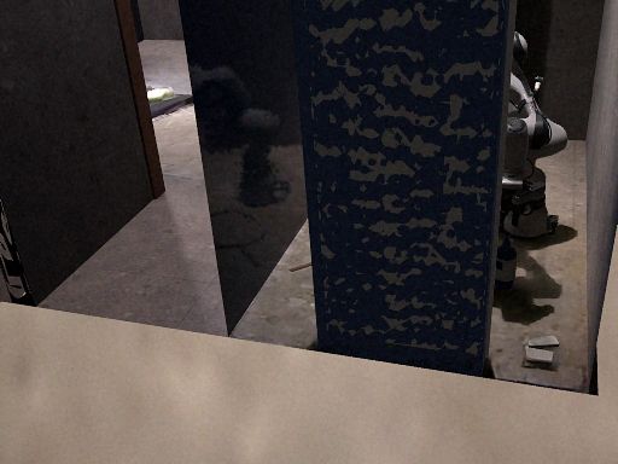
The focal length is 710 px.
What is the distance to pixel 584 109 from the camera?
3260 millimetres

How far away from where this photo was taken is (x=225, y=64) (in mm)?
1986

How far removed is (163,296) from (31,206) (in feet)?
1.75

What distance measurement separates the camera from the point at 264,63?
2.26 m

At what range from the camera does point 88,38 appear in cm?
256.4

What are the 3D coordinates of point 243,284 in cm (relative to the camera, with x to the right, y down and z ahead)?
(-21.3, 17.0, 228.3)

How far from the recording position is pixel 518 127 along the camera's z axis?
2054 millimetres

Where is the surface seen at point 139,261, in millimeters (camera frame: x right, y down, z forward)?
(-638, 111, 2651)

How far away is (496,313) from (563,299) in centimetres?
23.2

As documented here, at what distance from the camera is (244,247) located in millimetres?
2261

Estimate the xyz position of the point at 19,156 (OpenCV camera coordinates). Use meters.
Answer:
(-0.938, -0.245, 2.288)

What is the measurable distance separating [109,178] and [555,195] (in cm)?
179.7

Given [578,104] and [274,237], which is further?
[578,104]

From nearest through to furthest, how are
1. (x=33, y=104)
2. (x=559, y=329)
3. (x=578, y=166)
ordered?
(x=559, y=329), (x=33, y=104), (x=578, y=166)

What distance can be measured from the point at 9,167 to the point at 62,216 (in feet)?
1.06

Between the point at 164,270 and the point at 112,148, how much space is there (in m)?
0.56

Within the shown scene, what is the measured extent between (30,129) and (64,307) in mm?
608

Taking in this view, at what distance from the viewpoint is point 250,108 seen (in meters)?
2.19

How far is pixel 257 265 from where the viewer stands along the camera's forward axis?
7.830 ft

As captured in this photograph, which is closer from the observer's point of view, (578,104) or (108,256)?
(108,256)

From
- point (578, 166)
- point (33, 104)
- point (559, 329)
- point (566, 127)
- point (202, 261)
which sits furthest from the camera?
point (566, 127)

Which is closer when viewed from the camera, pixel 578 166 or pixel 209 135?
pixel 209 135

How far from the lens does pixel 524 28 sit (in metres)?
3.17
